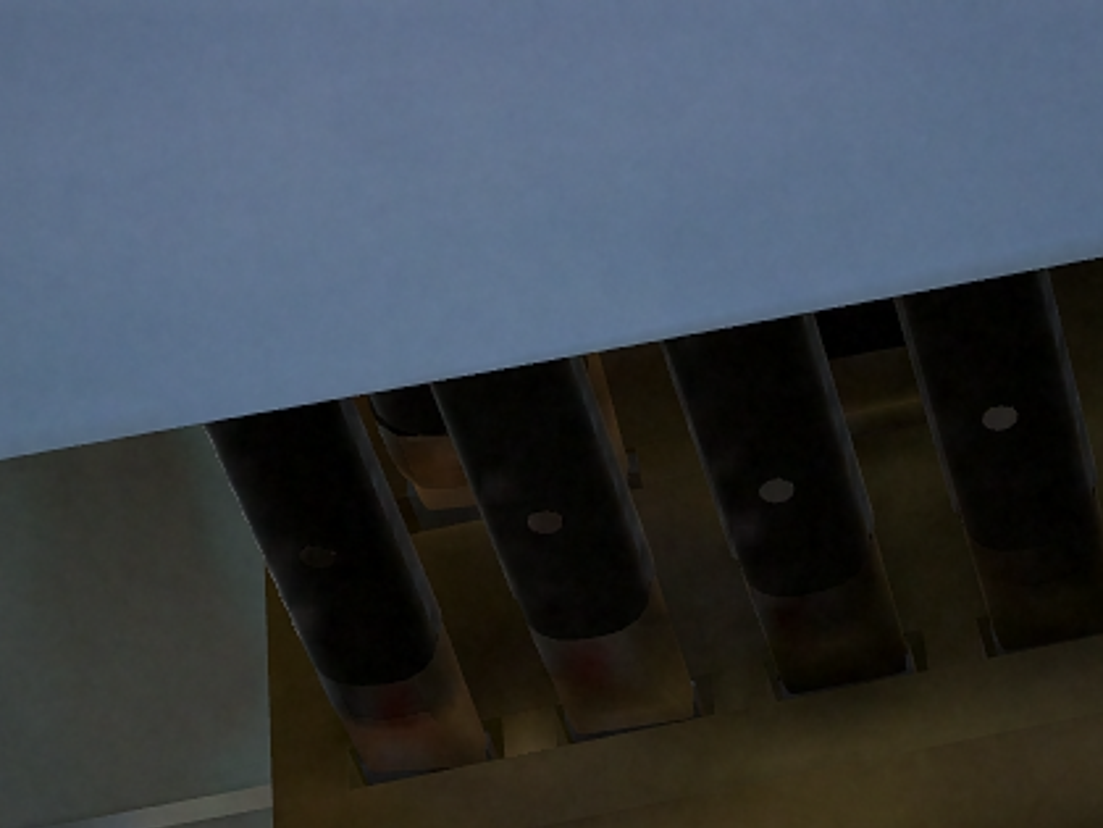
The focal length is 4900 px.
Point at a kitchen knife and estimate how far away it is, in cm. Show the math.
Position in the image: (353, 647)
Opposite edges: (289, 616), (419, 562)
Apparent size = √((419 - 289)² + (616 - 562)²) = 141 px
True size ≈ 1.0 cm
Depth = focal length × true size / apparent size = 4900 × 1.0 / 141 = 34.8 cm
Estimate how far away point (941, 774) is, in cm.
35.6
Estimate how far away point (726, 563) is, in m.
0.370
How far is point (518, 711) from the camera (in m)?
0.366
